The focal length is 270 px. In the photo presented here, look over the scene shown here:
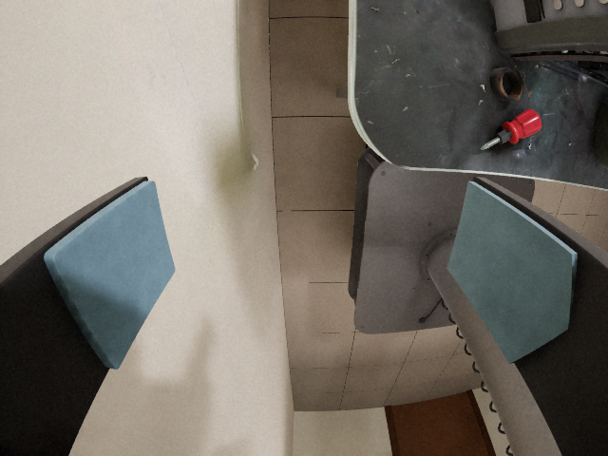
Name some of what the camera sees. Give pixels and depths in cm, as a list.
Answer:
- small brown tape roll [499,74]: 20.2 cm
- red handled screwdriver [533,121]: 21.1 cm

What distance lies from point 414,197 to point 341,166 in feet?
1.472

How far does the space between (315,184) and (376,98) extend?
0.818m

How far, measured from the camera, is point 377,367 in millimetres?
1651

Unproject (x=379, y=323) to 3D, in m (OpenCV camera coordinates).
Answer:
(0.247, 0.313, 0.829)

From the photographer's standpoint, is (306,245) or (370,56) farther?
(306,245)

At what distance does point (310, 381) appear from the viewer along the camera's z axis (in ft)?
5.682

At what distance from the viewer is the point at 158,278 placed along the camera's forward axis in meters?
0.064

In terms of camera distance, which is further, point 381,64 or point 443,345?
point 443,345

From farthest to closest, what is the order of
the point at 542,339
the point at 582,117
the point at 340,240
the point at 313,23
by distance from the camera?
1. the point at 340,240
2. the point at 313,23
3. the point at 582,117
4. the point at 542,339

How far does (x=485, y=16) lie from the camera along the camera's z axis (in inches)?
7.28

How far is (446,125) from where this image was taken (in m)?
0.250

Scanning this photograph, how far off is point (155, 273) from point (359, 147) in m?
1.006

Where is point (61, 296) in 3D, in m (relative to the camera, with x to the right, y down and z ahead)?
(-0.042, 0.012, 0.032)

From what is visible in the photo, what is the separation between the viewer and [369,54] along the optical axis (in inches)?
8.69

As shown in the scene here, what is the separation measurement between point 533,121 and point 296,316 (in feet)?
4.476

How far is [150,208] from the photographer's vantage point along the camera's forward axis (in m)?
0.061

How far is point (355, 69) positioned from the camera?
0.750 feet
